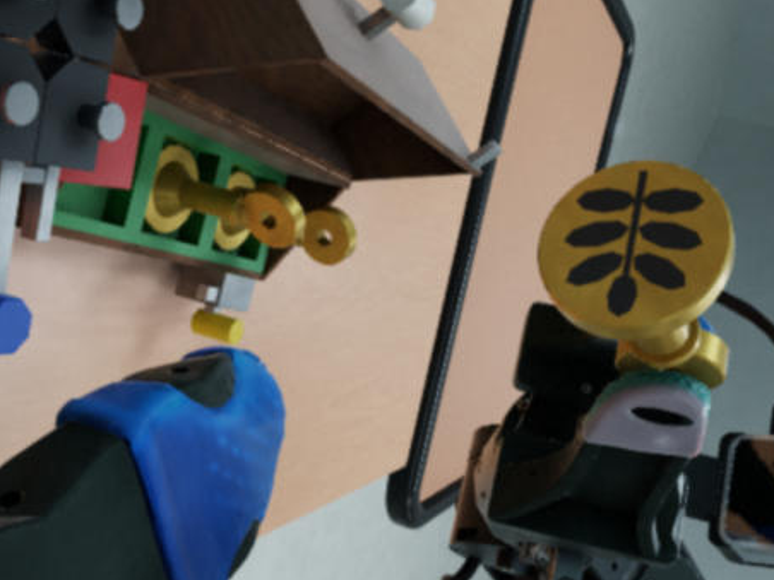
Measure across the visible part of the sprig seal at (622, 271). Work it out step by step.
Actual size ≈ 3.8 cm
Opposite edges: (539, 267), (727, 277)
Size in pixels = √((727 - 539)² + (277 - 267)²) = 188 px
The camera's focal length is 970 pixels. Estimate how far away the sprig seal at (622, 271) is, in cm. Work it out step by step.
Distance from the camera = focal length · actual size / size in pixels = 970 · 3.8 / 188 = 19.6 cm
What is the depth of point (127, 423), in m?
0.089
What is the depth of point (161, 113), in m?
0.391
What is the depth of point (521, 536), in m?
0.364
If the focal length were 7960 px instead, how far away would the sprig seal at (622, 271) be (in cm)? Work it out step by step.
Distance from the camera = focal length · actual size / size in pixels = 7960 · 3.8 / 188 = 160.9 cm
